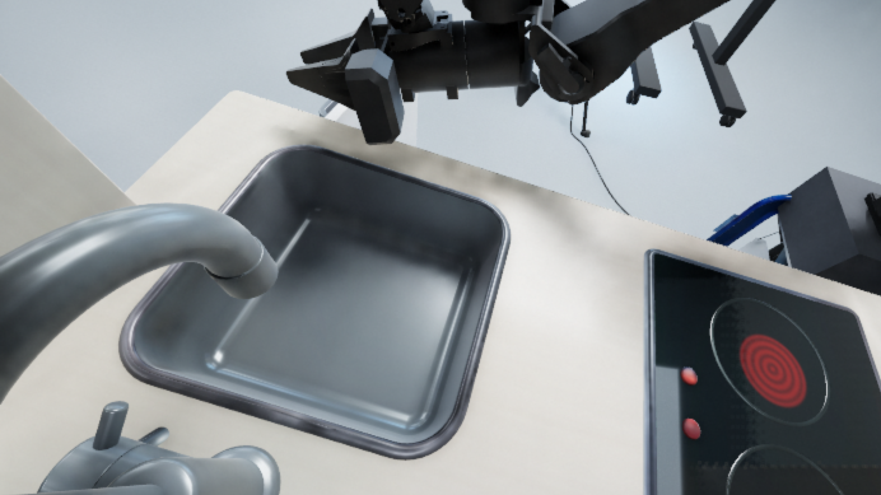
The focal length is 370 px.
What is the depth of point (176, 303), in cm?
26.4
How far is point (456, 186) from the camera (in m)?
0.348
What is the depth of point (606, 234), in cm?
35.1
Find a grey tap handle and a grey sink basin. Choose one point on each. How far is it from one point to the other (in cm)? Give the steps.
Grey tap handle: at (74, 470), depth ≈ 15.0 cm
Grey sink basin: at (388, 288), depth ≈ 36.3 cm
Offset across the image ≈ 8.2 cm
Depth offset = 36.3 - 15.0 = 21.3 cm
Distance = √(offset across the image² + depth offset²) = √(8.2² + 21.3²) = 22.8 cm
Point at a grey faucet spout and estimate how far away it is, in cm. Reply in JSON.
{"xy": [43, 285], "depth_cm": 7.2}
